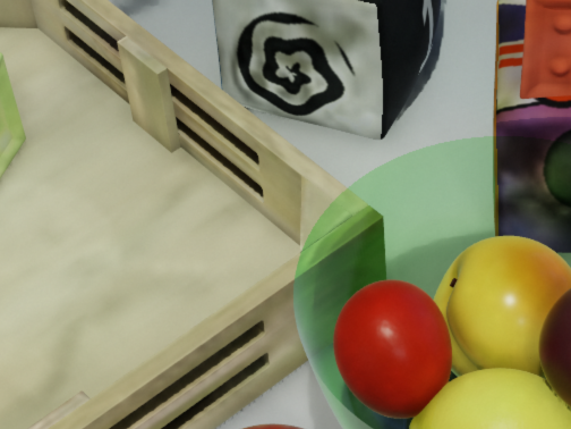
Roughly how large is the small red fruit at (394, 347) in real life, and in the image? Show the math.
Physical size ≈ 4.6 cm
Edge pixels: (347, 300), (438, 391)
Apparent size = √((438 − 347)² + (391 − 300)²) = 129 px
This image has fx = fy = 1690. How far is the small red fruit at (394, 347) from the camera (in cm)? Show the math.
Distance = focal length × physical size ÷ apparent size = 1690 × 4.6 ÷ 129 = 60.3 cm
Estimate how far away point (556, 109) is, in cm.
65.9
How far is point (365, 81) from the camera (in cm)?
73.8
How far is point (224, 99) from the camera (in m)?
0.710
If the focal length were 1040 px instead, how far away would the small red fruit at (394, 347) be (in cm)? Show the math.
Distance = focal length × physical size ÷ apparent size = 1040 × 4.6 ÷ 129 = 37.1 cm
